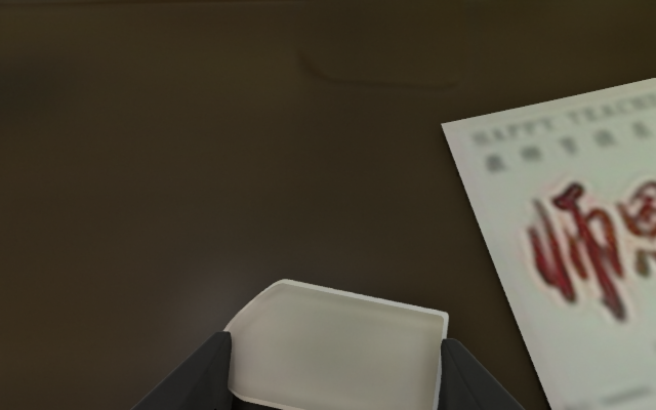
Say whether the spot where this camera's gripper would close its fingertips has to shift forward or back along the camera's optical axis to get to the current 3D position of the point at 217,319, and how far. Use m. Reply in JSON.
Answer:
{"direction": "forward", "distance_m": 0.020}

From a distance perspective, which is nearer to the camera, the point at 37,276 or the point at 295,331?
the point at 295,331

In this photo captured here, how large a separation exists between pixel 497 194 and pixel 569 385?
0.164ft

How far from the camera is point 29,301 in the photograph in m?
0.130

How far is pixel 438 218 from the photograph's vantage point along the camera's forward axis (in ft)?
0.459

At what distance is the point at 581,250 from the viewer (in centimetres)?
13.5

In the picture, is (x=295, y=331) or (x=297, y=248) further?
(x=297, y=248)

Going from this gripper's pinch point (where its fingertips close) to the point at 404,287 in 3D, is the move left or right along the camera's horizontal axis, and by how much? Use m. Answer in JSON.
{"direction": "right", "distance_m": 0.018}

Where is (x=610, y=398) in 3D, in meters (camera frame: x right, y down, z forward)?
(0.065, 0.044, 0.120)

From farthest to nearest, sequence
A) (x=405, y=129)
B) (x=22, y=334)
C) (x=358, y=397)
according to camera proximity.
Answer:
(x=405, y=129) → (x=22, y=334) → (x=358, y=397)

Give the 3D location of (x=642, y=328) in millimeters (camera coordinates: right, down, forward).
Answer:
(76, 30, 127)

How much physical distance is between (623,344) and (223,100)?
0.405 feet

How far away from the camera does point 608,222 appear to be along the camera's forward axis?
0.138 metres

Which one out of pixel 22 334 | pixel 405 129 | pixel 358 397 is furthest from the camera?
pixel 405 129

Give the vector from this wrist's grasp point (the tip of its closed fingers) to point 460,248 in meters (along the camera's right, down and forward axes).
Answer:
(0.033, -0.020, 0.028)

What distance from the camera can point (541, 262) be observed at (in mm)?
133

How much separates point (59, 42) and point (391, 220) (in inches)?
4.54

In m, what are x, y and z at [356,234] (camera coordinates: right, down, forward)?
(0.007, 0.008, 0.138)

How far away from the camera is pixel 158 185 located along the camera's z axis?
143 mm

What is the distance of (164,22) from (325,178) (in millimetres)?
75

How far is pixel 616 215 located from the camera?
0.139 m

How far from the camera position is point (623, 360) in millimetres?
124

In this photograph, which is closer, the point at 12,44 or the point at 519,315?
the point at 519,315

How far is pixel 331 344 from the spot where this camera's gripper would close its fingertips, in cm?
0.4

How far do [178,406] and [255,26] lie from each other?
0.123m

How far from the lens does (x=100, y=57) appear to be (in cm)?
15.9
